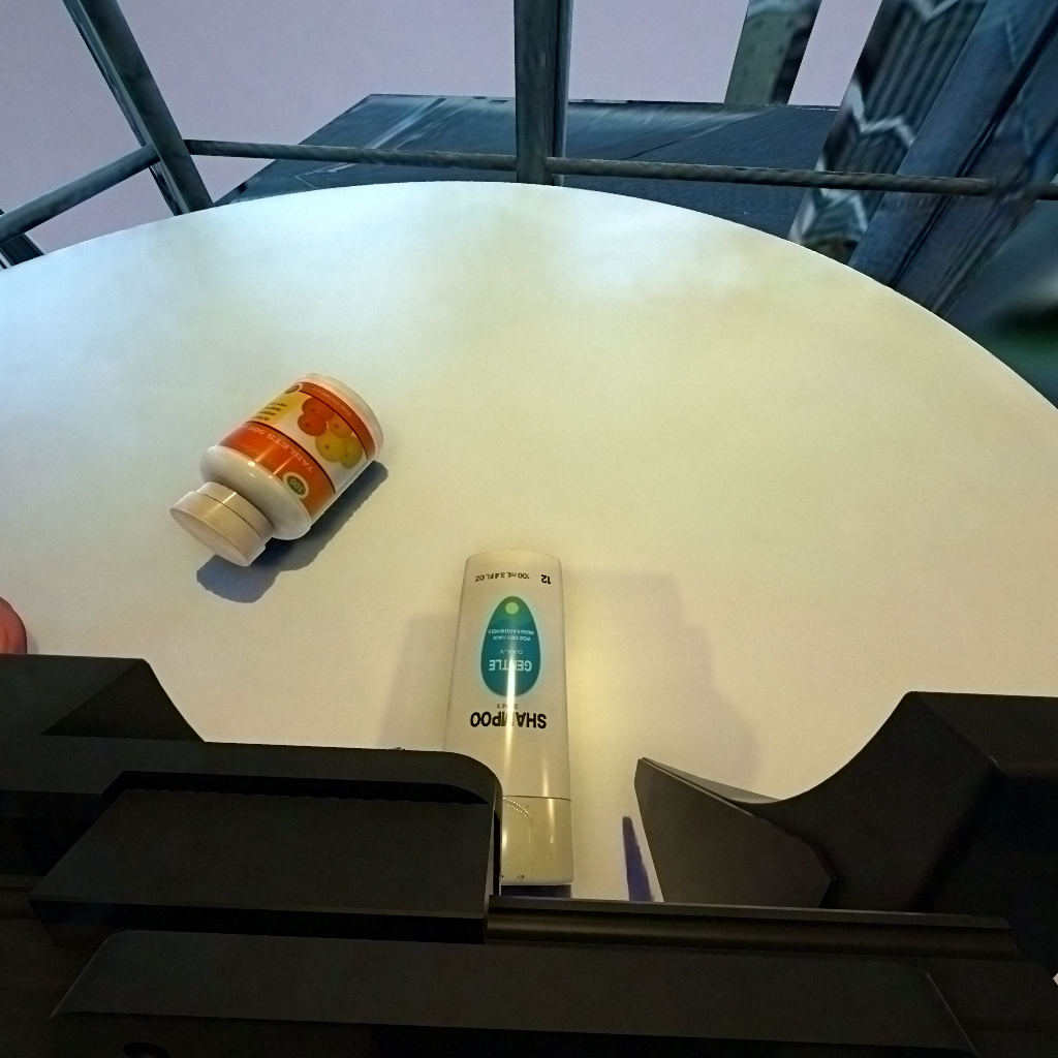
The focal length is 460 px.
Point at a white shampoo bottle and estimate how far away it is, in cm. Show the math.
Pixel: (500, 715)
Edge pixels: (497, 549), (507, 796)
Size in the image = √((507 - 497)² + (796 - 549)²) = 247 px
Physical size ≈ 9.4 cm
Distance from the camera = focal length × physical size / size in the image = 460 × 9.4 / 247 = 17.5 cm
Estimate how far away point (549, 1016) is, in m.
0.024
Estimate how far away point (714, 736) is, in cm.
18.4
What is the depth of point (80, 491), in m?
0.265
